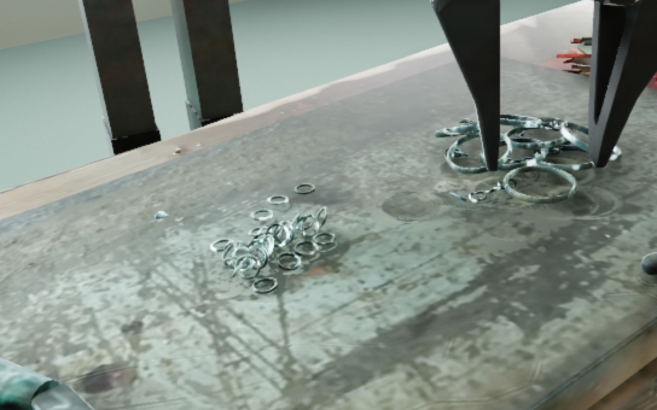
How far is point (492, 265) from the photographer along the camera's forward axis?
257mm

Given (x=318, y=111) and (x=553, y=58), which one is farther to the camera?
(x=553, y=58)

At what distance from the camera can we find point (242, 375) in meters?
0.22

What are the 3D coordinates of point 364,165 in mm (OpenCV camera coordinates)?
(15, -17, 334)

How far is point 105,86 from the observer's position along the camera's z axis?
0.79 metres

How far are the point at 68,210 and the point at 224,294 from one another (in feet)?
0.33

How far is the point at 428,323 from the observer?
0.23m

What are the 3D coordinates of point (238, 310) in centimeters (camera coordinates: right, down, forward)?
(-2.8, 3.3, 24.6)

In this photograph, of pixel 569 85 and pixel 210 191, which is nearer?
pixel 210 191

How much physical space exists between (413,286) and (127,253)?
0.10 meters

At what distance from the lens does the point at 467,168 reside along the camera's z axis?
324mm

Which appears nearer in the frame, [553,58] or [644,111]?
[644,111]

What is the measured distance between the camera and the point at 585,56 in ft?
1.36

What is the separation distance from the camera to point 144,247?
0.29 metres

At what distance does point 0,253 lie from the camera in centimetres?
29.1

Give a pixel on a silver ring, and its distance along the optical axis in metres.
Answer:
[556, 199], 0.287 metres

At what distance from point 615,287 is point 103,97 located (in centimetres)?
65.4

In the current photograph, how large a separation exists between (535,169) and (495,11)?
89 mm
